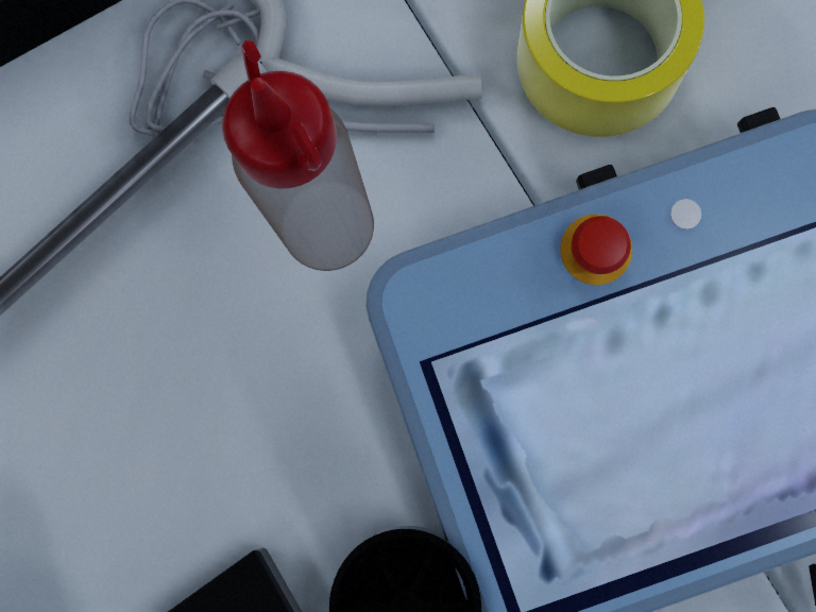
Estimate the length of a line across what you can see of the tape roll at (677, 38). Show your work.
Real span ≈ 10.1 cm
Edge pixels: (517, 68), (688, 68)
Span in pixels = 688 - 517 = 171 px
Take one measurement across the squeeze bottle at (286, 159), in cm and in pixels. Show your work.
Real span ≈ 5.7 cm
Edge pixels: (244, 190), (342, 121)
Span in pixels = √((342 - 244)² + (190 - 121)²) = 120 px
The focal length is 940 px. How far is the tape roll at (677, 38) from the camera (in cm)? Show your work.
Depth = focal length · real span / span in pixels = 940 · 10.1 / 171 = 55.5 cm
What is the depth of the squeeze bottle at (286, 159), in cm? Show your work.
Depth = focal length · real span / span in pixels = 940 · 5.7 / 120 = 44.6 cm
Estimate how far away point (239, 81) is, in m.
0.584
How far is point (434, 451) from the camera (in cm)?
51.8
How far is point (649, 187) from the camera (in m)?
0.530
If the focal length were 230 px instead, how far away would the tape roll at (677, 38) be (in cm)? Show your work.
Depth = focal length · real span / span in pixels = 230 · 10.1 / 171 = 13.6 cm
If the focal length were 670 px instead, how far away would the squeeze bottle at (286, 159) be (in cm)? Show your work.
Depth = focal length · real span / span in pixels = 670 · 5.7 / 120 = 31.8 cm
